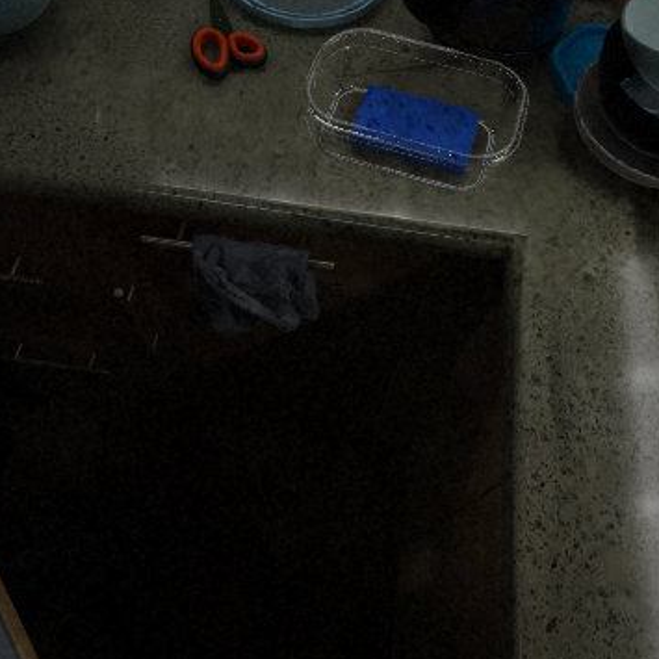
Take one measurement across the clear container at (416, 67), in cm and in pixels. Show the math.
Actual span ≈ 19.5 cm
Opposite edges: (306, 81), (519, 139)
Span in pixels = √((519 − 306)² + (139 − 81)²) = 221 px
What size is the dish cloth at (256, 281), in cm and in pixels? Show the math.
Actual span ≈ 13.2 cm
Opposite edges: (195, 286), (315, 278)
Span in pixels = √((315 − 195)² + (286 − 278)²) = 120 px
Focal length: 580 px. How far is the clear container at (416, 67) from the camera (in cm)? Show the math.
Depth = focal length × actual span / span in pixels = 580 × 19.5 / 221 = 51.2 cm
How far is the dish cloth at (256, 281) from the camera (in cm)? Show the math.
Depth = focal length × actual span / span in pixels = 580 × 13.2 / 120 = 63.8 cm
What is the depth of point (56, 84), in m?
0.574
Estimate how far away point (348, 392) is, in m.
1.004
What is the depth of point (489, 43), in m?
0.596
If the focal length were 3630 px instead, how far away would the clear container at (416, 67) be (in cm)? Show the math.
Depth = focal length × actual span / span in pixels = 3630 × 19.5 / 221 = 320.3 cm
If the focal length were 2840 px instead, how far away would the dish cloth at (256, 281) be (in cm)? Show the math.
Depth = focal length × actual span / span in pixels = 2840 × 13.2 / 120 = 312.4 cm
